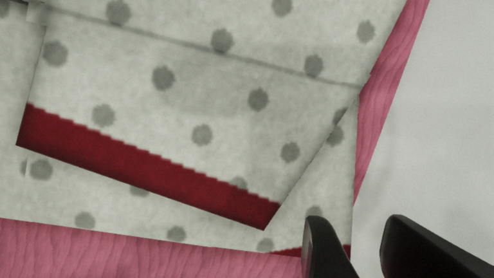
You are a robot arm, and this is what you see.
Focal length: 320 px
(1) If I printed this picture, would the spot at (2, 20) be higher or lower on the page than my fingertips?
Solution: Higher
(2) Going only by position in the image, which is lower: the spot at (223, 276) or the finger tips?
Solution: The spot at (223, 276)
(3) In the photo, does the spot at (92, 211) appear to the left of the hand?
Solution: Yes
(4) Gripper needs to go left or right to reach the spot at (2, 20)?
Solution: left
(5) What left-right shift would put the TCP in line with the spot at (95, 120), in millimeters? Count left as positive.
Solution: 92
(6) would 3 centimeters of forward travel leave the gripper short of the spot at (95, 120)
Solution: No
